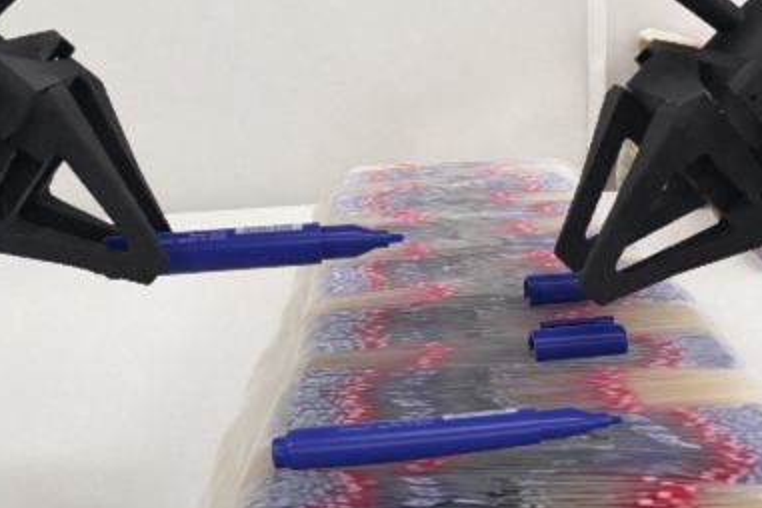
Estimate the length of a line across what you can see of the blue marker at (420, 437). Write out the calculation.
Physical size ≈ 12.3 cm
Edge pixels: (272, 451), (621, 420)
Apparent size = √((621 − 272)² + (451 − 420)²) = 350 px
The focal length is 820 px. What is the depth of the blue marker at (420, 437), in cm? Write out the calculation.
Depth = focal length × physical size ÷ apparent size = 820 × 12.3 ÷ 350 = 28.8 cm
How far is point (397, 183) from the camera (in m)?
0.660
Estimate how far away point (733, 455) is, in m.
0.272
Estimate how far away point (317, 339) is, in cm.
38.6
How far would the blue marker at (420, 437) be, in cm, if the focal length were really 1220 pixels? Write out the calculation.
Depth = focal length × physical size ÷ apparent size = 1220 × 12.3 ÷ 350 = 42.9 cm
